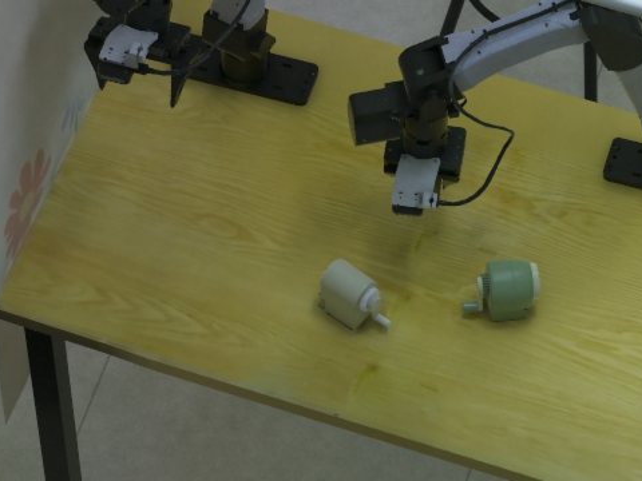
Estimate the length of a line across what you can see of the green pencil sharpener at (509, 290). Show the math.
True size ~ 8.4 cm
Edges: (476, 290), (540, 290)
Size in pixels = 540 - 476 = 64 px
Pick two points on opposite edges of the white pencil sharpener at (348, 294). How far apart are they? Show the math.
True size ~ 11.0 cm
Edges: (322, 276), (388, 324)
Size in pixels = sqrt((388 - 322)**2 + (324 - 276)**2) = 82 px
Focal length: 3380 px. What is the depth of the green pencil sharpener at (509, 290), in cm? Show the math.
Depth = focal length * true size / size in pixels = 3380 * 8.4 / 64 = 443.6 cm
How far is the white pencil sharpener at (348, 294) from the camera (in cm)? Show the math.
Depth = focal length * true size / size in pixels = 3380 * 11.0 / 82 = 453.4 cm
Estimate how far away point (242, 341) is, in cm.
447.0
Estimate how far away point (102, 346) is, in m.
4.475
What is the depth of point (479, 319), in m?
4.493
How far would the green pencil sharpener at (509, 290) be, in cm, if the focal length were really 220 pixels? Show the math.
Depth = focal length * true size / size in pixels = 220 * 8.4 / 64 = 28.9 cm
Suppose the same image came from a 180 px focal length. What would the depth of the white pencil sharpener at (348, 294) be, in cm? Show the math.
Depth = focal length * true size / size in pixels = 180 * 11.0 / 82 = 24.1 cm
